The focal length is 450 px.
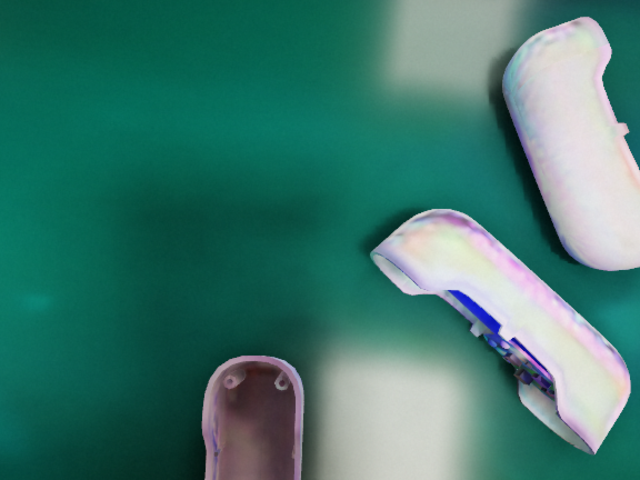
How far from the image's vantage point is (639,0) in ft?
0.615

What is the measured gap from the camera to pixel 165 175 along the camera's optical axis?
0.169 m

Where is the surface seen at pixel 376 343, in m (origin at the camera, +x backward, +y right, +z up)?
(-0.161, 0.020, -0.037)

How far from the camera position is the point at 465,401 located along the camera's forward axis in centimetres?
15.8

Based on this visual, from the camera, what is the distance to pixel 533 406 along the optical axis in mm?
156

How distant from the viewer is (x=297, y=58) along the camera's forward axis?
0.179 metres

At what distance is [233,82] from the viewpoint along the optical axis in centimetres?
17.6

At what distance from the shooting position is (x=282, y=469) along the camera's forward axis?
0.489 feet

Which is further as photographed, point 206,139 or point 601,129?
point 206,139

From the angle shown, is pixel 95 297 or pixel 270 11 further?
pixel 270 11

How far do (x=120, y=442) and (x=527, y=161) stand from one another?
0.179 m

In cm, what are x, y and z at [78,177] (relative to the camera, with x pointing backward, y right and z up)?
(-16.8, -8.9, 2.3)

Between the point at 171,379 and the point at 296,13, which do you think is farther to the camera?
the point at 296,13

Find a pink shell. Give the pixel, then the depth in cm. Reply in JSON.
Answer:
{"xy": [269, 428], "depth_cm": 15.2}

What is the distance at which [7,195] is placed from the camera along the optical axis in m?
0.166

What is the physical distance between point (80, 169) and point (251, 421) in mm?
110

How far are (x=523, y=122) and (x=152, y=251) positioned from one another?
5.56 inches

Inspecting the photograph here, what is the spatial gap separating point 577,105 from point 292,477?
154mm
